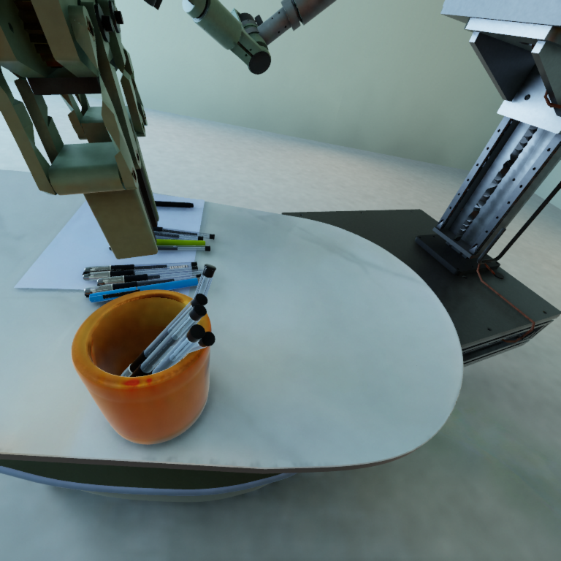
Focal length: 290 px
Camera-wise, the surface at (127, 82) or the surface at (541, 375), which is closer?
surface at (127, 82)

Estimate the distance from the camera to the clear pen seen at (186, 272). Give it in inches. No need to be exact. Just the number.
17

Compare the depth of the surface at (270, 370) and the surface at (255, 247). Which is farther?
surface at (255, 247)

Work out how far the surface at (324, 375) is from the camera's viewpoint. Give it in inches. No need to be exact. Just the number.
14

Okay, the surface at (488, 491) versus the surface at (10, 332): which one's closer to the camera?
surface at (10, 332)

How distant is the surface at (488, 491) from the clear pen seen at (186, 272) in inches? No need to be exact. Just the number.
36

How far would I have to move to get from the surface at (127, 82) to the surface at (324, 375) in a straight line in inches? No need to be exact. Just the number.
13

